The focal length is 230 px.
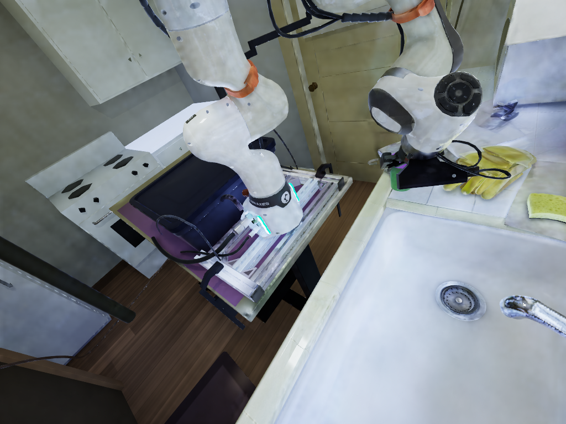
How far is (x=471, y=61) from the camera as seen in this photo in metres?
1.194

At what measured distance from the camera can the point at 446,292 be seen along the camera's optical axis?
2.248 ft

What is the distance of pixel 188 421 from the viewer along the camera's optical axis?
4.228 feet

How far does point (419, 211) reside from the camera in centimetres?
69.9

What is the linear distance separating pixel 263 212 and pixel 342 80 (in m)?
1.475

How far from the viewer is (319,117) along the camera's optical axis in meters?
2.018

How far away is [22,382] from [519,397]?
5.964ft

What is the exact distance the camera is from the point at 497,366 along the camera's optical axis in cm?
53.4

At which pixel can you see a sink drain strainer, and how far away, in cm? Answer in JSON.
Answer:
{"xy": [458, 304], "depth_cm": 66.3}

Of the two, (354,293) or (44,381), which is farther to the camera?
(44,381)

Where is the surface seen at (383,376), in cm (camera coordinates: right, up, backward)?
(25.1, -41.4, -58.5)

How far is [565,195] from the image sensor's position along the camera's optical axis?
22.74 inches

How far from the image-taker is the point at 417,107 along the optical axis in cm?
39.1

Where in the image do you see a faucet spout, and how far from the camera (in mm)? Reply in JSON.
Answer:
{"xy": [513, 307], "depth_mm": 295}

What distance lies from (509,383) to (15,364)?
3.300ft

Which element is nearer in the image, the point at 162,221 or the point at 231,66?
the point at 231,66

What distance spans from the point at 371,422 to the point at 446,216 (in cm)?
55.1

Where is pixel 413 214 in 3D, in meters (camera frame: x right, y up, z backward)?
(0.397, -0.008, -0.712)

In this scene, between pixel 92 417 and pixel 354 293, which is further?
pixel 92 417

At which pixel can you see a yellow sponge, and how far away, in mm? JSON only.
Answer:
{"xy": [543, 201], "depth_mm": 562}
